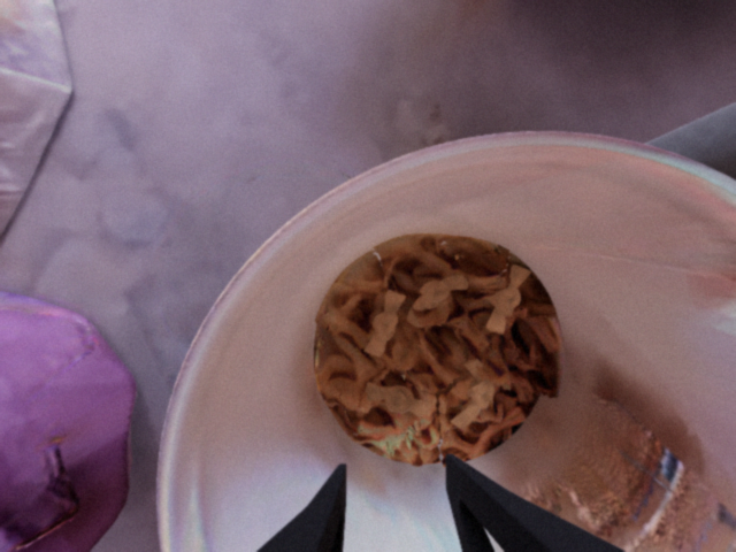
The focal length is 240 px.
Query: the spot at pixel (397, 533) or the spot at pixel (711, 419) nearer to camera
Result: the spot at pixel (711, 419)
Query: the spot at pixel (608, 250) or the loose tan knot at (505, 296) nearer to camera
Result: the spot at pixel (608, 250)
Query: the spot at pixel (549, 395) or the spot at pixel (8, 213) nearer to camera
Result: the spot at pixel (549, 395)
